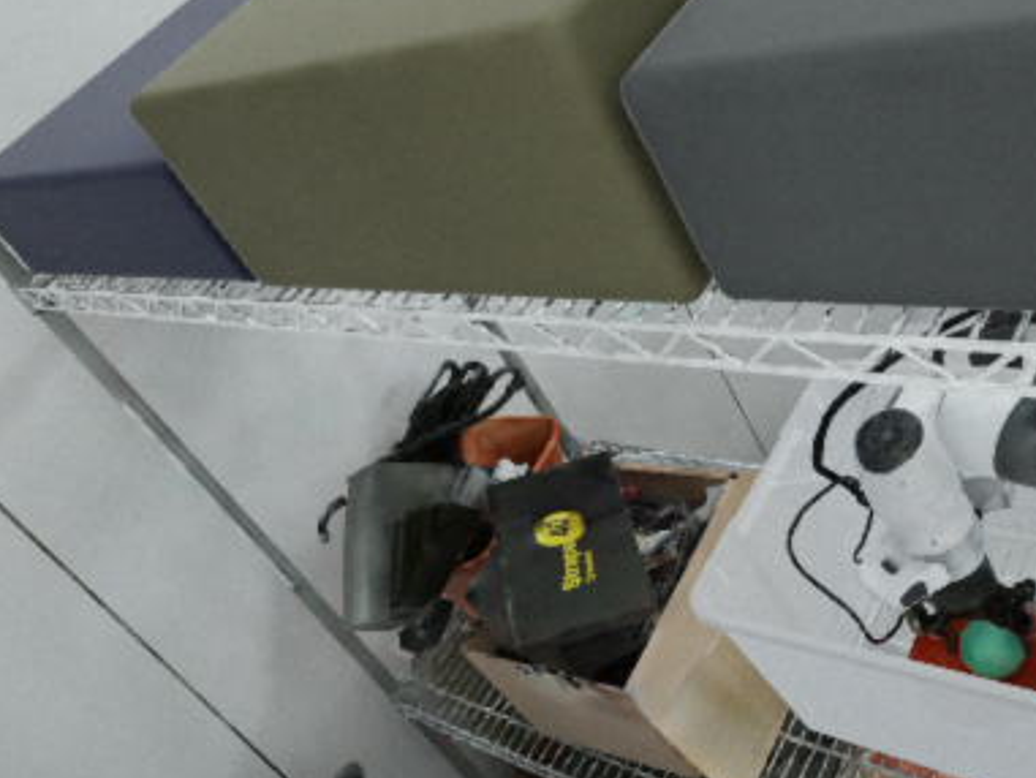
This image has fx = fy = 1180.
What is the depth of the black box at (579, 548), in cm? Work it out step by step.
Physical size ~ 16.5 cm
Edges: (500, 571), (632, 533)
Size in the image = sqrt((632 - 500)**2 + (571 - 533)**2) = 137 px
Distance from the camera = focal length * physical size / size in the image = 1180 * 16.5 / 137 = 142.1 cm
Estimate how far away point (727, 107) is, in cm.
54.6
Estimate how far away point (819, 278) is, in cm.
59.3
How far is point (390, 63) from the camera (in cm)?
66.2
